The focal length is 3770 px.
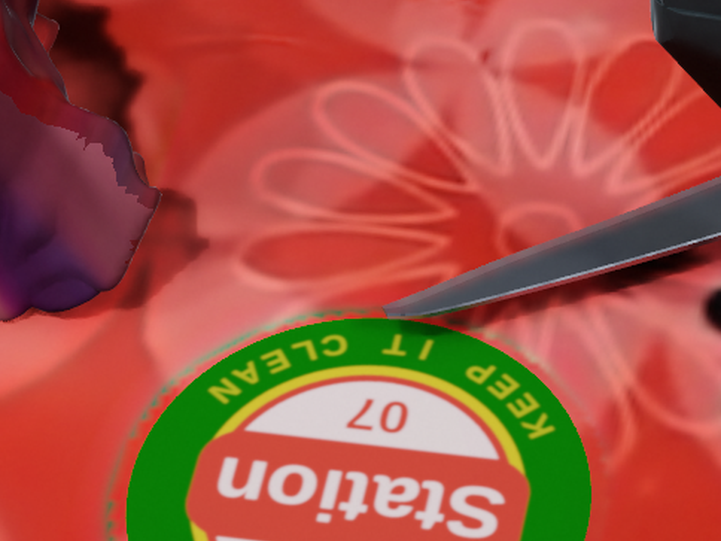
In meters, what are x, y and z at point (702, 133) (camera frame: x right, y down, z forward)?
(0.059, -0.024, 0.650)

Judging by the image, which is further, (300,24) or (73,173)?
(300,24)

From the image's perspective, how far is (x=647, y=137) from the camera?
65.0cm

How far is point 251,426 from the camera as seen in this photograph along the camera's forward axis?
0.611 m

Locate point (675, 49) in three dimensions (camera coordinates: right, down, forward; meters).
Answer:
(0.045, -0.032, 0.541)

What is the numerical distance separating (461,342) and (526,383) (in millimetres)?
14

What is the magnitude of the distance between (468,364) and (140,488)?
5.8 centimetres

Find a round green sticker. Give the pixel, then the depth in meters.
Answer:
(361,476), 0.603 meters

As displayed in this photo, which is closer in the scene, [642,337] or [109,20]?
[642,337]

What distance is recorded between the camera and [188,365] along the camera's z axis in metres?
0.621

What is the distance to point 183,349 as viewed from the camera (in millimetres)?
624

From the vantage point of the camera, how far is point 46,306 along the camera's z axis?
0.628 m

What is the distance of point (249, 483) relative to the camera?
1.979ft

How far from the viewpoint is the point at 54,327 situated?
62.9 cm

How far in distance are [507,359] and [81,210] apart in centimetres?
7.4

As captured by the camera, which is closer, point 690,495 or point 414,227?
point 690,495

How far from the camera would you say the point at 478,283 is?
62.0cm
